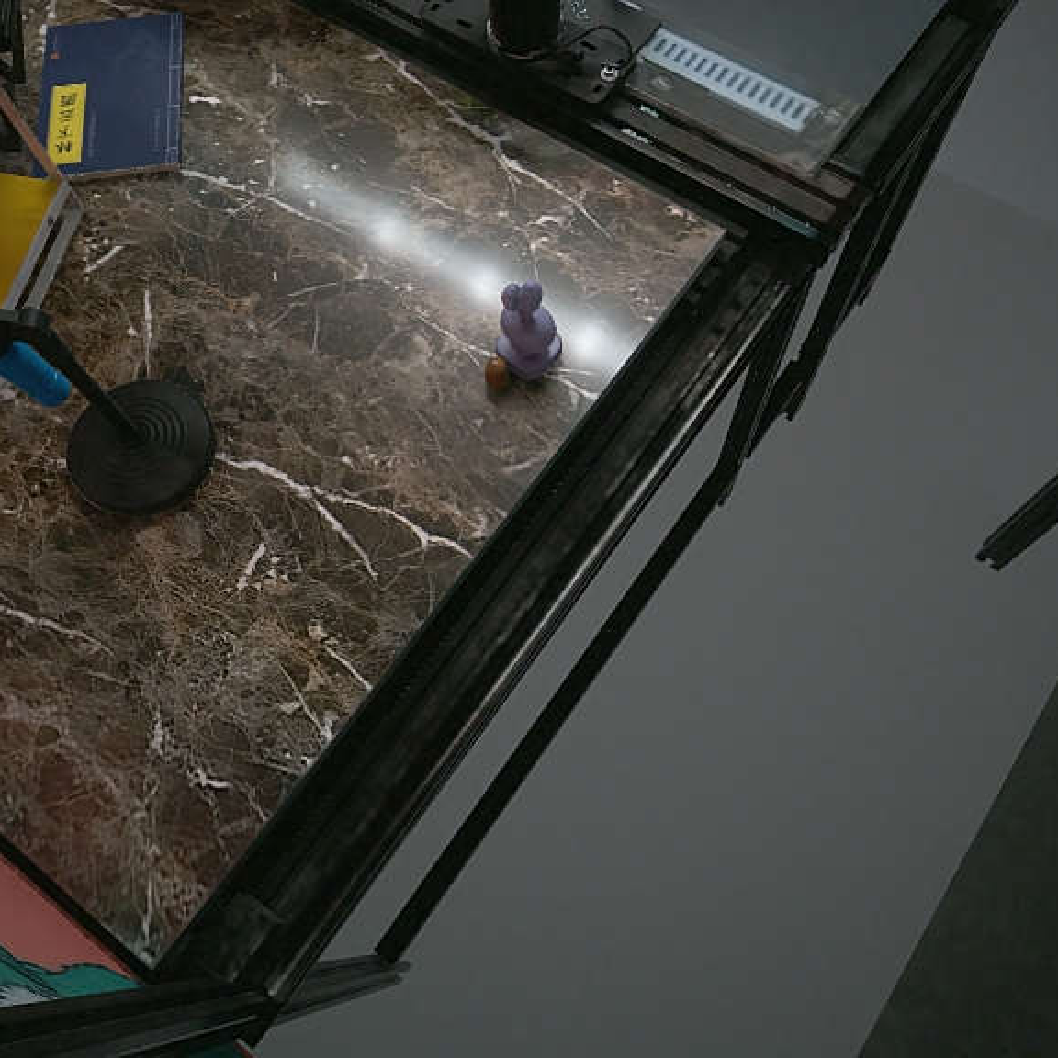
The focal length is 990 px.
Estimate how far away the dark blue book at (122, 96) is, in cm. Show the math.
Real span ≈ 13.3 cm
Opposite edges: (40, 96), (183, 96)
Span in the image = 183 − 40 = 143 px
Depth = focal length × real span / span in the image = 990 × 13.3 / 143 = 92.1 cm
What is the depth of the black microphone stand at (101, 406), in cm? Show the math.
Real span ≈ 19.0 cm
Opposite edges: (1, 308), (189, 494)
Span in the image = √((189 − 1)² + (494 − 308)²) = 264 px
Depth = focal length × real span / span in the image = 990 × 19.0 / 264 = 71.2 cm
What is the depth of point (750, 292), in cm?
86.0
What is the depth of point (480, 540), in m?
0.73
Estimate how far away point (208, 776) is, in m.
0.68
